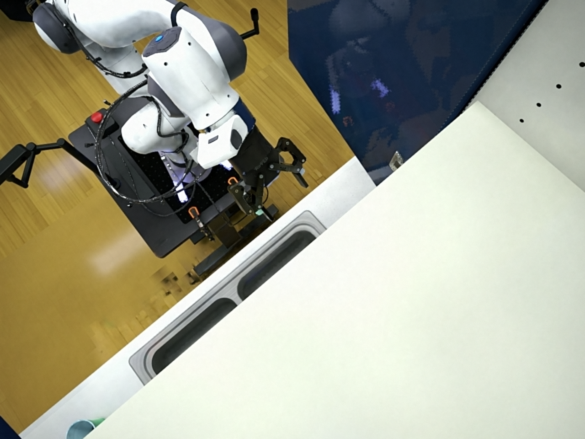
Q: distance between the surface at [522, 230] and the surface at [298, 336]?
27.2 cm

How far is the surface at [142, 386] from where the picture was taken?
128.4 cm

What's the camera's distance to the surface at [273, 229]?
143.2 cm

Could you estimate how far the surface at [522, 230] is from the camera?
41.9 cm

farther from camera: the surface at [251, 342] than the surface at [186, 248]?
Nope

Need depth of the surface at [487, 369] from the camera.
38.0 cm

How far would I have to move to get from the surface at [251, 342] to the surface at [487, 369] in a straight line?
24.0 cm

